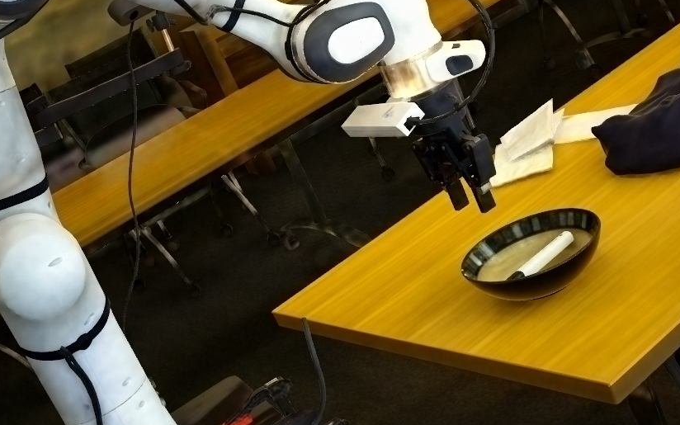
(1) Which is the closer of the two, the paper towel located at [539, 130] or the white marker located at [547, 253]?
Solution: Comparing how far the paper towel located at [539, 130] and the white marker located at [547, 253] are from the camera, the nearer is the white marker.
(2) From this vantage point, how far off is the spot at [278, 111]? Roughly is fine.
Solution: In camera coordinates, the spot at [278, 111] has a depth of 3.3 m.
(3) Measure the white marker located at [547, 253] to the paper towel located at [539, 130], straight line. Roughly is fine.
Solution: The direct distance between the white marker located at [547, 253] and the paper towel located at [539, 130] works out to 0.6 m.
